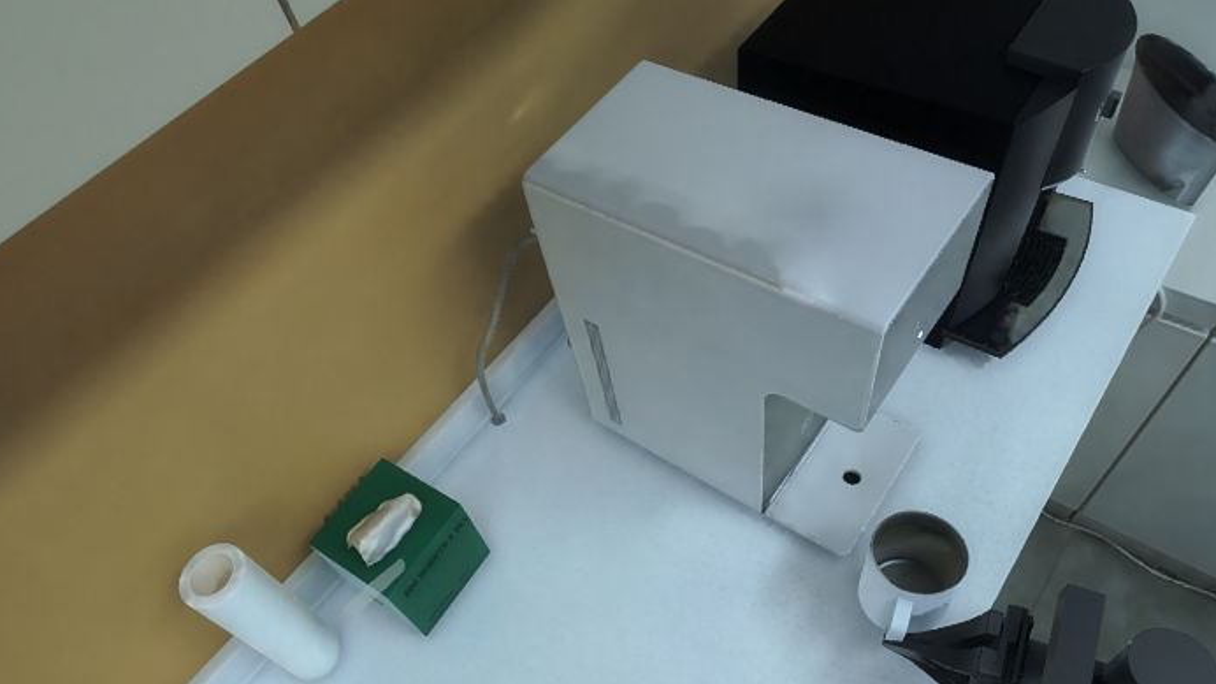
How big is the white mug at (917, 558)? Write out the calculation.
Real size ≈ 12.0 cm
Endpoints: (895, 639), (930, 513)
Size in the image = √((930 − 895)² + (639 − 513)²) = 131 px
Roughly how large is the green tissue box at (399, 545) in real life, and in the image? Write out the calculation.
Real size ≈ 14.6 cm
Endpoints: (349, 613), (441, 492)
Size in the image = √((441 − 349)² + (613 − 492)²) = 152 px
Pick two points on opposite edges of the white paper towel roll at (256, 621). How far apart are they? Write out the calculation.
Real size ≈ 6.0 cm
Endpoints: (243, 641), (281, 585)
Size in the image = √((281 − 243)² + (641 − 585)²) = 68 px
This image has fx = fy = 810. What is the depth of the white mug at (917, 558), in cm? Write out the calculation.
Depth = focal length × real size / size in the image = 810 × 12.0 / 131 = 74.2 cm
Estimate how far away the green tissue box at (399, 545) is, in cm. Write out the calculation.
Depth = focal length × real size / size in the image = 810 × 14.6 / 152 = 77.8 cm
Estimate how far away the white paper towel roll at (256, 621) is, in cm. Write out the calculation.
Depth = focal length × real size / size in the image = 810 × 6.0 / 68 = 71.5 cm
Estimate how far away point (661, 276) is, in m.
0.655
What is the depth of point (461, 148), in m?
0.797
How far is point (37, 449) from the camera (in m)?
0.591
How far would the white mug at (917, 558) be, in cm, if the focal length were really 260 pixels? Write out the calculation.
Depth = focal length × real size / size in the image = 260 × 12.0 / 131 = 23.8 cm
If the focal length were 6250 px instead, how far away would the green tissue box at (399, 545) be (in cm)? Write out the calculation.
Depth = focal length × real size / size in the image = 6250 × 14.6 / 152 = 600.3 cm
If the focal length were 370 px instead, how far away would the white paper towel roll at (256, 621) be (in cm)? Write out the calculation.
Depth = focal length × real size / size in the image = 370 × 6.0 / 68 = 32.6 cm
